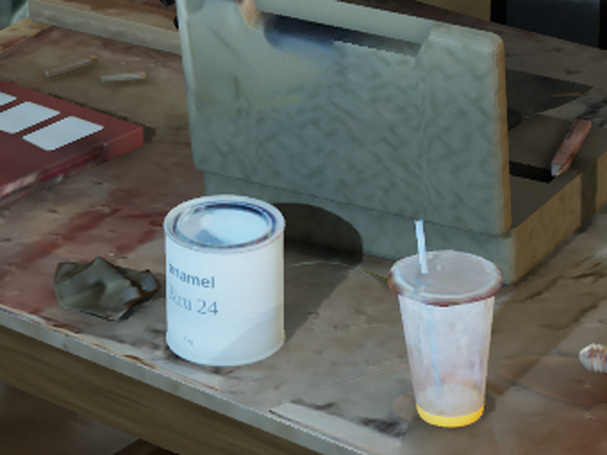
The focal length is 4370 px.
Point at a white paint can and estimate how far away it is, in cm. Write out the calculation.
Location: (249, 232)
Edge pixels: (224, 194), (224, 365)
Apparent size = 365 - 194 = 171 px
Actual size ≈ 16.1 cm
Depth = focal length × actual size / apparent size = 4370 × 16.1 / 171 = 411.4 cm
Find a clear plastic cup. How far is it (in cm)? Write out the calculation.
Location: (441, 320)
Edge pixels: (424, 419), (450, 250)
Apparent size = √((450 - 424)² + (419 - 250)²) = 171 px
Actual size ≈ 15.3 cm
Depth = focal length × actual size / apparent size = 4370 × 15.3 / 171 = 391.0 cm
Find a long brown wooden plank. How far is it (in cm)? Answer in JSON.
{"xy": [152, 27], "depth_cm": 459.0}
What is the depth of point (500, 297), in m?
4.10
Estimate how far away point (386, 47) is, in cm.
397.2
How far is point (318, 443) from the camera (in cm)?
388.2
